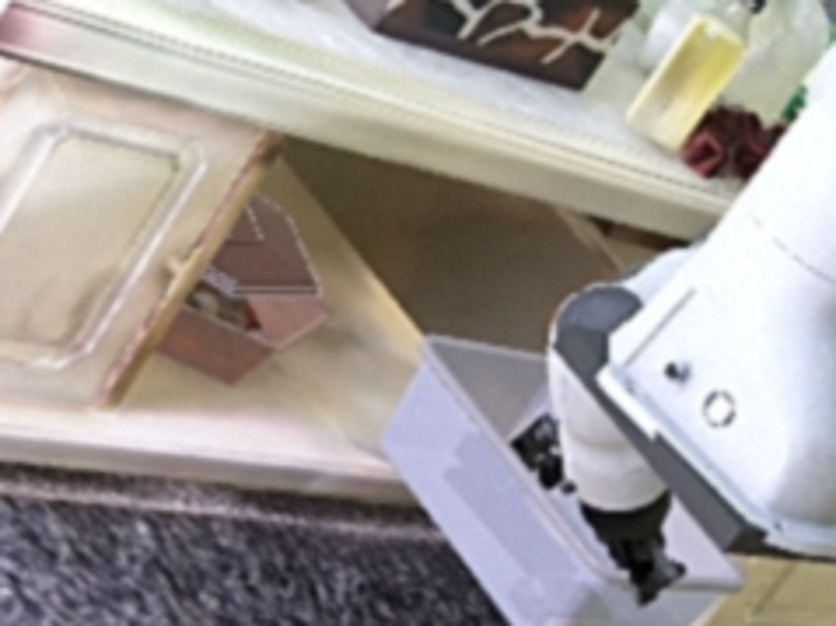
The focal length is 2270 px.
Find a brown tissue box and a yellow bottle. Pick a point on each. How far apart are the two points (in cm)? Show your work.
Brown tissue box: pixel (449, 1), depth ≈ 186.1 cm
Yellow bottle: pixel (662, 113), depth ≈ 203.6 cm
Gap in the image plane ≈ 19.1 cm
Depth gap = 203.6 − 186.1 = 17.5 cm
Distance = √(gap in the image plane² + depth gap²) = √(19.1² + 17.5²) = 25.9 cm
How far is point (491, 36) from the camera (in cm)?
192.3
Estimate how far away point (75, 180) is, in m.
1.647
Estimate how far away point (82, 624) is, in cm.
170.5
